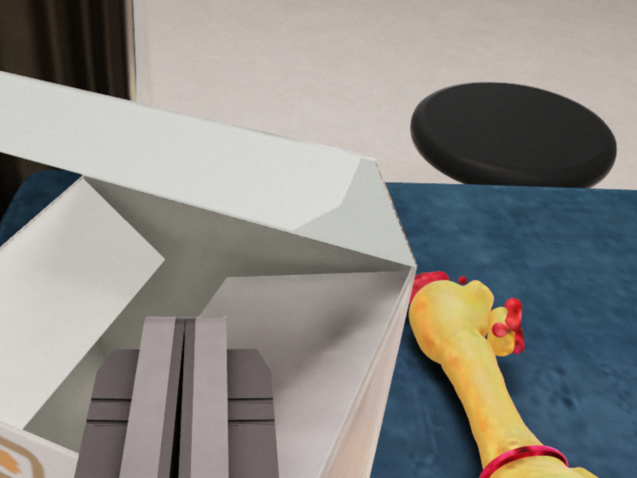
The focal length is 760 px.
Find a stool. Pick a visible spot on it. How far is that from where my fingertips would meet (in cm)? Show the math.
Where the fingertips would meet: at (187, 383), depth ≈ 12.7 cm
Stool: at (471, 113), depth ≈ 127.9 cm
Ahead = object depth − fingertip depth = 127.9 − 12.7 = 115.2 cm
Right of the fingertips ≈ 41.0 cm
Down from the fingertips ≈ -22.4 cm
Total distance = √(ahead² + right² + down²) = √(115.2² + 41.0² + (-22.4)²) = 124.3 cm
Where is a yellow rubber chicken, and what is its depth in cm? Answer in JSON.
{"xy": [443, 337], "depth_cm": 41.6}
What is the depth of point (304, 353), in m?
0.172
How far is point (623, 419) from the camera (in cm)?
40.9
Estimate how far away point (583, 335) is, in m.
0.460
